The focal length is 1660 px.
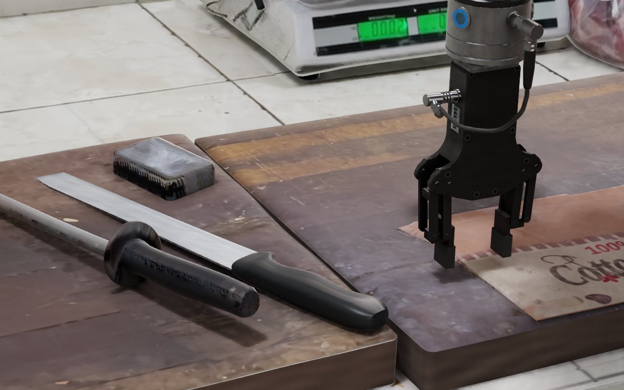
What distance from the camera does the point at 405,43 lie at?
1668mm

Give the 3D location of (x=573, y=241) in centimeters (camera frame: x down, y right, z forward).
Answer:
(3.4, 19.5, 124.3)

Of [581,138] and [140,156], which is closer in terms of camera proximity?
[140,156]

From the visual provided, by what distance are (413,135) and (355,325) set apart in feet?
1.195

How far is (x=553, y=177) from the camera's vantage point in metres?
1.362

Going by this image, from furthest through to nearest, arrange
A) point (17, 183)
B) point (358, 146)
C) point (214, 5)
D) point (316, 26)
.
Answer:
1. point (214, 5)
2. point (316, 26)
3. point (358, 146)
4. point (17, 183)

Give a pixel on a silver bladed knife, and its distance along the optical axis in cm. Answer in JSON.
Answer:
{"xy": [330, 294], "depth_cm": 112.3}

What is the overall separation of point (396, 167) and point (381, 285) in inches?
8.47

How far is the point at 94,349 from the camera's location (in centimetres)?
108.9

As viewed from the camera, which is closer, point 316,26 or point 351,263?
point 351,263

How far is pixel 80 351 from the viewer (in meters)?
1.086

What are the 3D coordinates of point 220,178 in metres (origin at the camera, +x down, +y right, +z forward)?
(-0.014, -0.074, 1.341)

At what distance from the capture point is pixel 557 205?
51.22 inches

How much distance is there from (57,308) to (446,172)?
283 mm

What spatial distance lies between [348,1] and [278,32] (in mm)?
77

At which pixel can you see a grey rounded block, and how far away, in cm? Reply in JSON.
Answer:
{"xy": [179, 170], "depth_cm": 130.9}

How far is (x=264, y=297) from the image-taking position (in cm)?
116.2

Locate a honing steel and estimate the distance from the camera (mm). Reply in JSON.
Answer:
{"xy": [131, 268], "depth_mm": 1154}

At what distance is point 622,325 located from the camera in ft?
3.820

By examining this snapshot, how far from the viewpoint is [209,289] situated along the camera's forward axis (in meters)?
1.095
